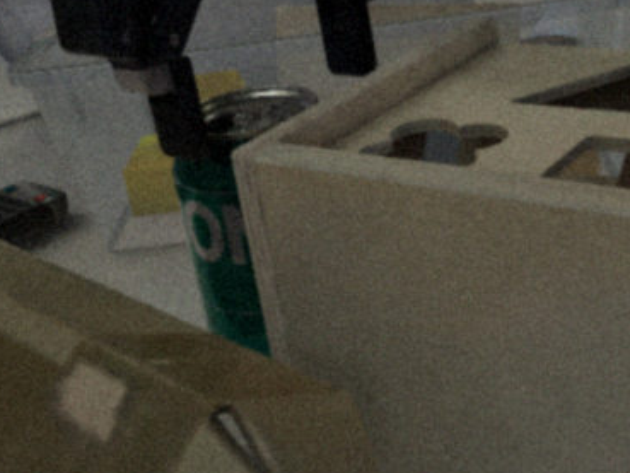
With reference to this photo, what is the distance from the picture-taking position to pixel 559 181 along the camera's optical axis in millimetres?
262

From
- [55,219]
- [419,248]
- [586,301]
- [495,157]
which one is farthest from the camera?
[55,219]

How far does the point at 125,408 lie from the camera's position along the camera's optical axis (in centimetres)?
25.6

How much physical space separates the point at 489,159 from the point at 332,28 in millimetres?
143

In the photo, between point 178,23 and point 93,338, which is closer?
point 93,338

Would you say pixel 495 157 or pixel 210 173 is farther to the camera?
pixel 210 173

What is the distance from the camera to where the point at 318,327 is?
0.327 m

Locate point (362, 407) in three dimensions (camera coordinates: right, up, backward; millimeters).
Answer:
(14, -51, -330)

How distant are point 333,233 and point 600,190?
81 mm

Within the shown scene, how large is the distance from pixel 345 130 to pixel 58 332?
113 mm

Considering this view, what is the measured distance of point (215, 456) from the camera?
0.235 meters

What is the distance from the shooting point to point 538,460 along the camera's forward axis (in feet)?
0.966

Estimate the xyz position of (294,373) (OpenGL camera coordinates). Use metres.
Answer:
(-0.005, -0.034, -0.277)

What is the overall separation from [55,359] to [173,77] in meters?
0.122

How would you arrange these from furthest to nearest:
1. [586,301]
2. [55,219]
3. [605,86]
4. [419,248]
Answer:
1. [55,219]
2. [605,86]
3. [419,248]
4. [586,301]

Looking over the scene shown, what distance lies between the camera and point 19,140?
82.5 cm

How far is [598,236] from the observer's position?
25.1 cm

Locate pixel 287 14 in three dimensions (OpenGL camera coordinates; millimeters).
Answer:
(-15, 119, -583)

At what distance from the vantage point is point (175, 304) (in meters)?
0.546

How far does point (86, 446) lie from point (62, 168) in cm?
52.0

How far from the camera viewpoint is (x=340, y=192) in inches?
11.70

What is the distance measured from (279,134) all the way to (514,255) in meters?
0.089
